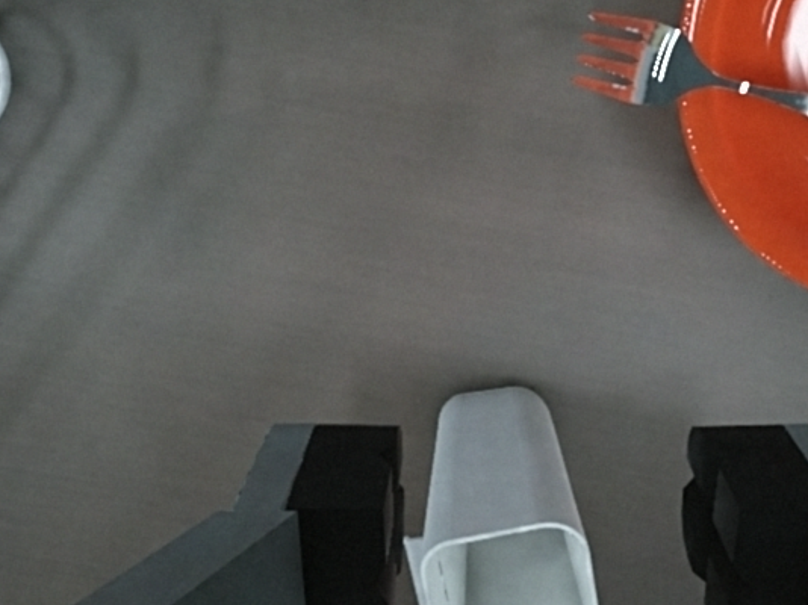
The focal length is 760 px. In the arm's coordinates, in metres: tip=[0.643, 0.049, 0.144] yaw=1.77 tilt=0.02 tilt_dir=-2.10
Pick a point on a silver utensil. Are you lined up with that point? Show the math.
Silver utensil: pixel (672, 58)
Going straight down, the gripper lands at: (505, 132)
Offset right in the image ≈ 0.049 m
Offset up in the image ≈ 0.034 m
Image right, in the arm's axes = (cos(yaw), sin(yaw)) = (cos(1.77), sin(1.77)) = (-0.198, 0.980)
Image up, in the arm's axes = (-sin(yaw), cos(yaw)) = (-0.980, -0.198)
Move = offset right × image right + offset up × image up = 0.049 × (-0.198, 0.980) + 0.034 × (-0.980, -0.198) = (-0.043, 0.041) m
Target = tip + move = (0.643, 0.049) + (-0.043, 0.041) = (0.600, 0.090) m
Length of the move = √((-0.043)² + 0.041²) = 0.059 m
Lined up (within 0.02 m)? 0.059 ≥ 0.02, so no
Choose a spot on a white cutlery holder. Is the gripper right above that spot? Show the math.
White cutlery holder: pixel (478, 580)
Going straight down, the gripper lands at: (505, 132)
Offset right in the image ≈ -0.010 m
Offset up in the image ≈ -0.185 m
Image right, in the arm's axes = (cos(yaw), sin(yaw)) = (cos(1.77), sin(1.77)) = (-0.198, 0.980)
Image up, in the arm's axes = (-sin(yaw), cos(yaw)) = (-0.980, -0.198)
Move = offset right × image right + offset up × image up = -0.010 × (-0.198, 0.980) + (-0.185) × (-0.980, -0.198) = (0.183, 0.027) m
Target = tip + move = (0.643, 0.049) + (0.183, 0.027) = (0.826, 0.076) m
Length of the move = √(0.183² + 0.027²) = 0.185 m
Lined up (within 0.02 m)? 0.185 ≥ 0.02, so no
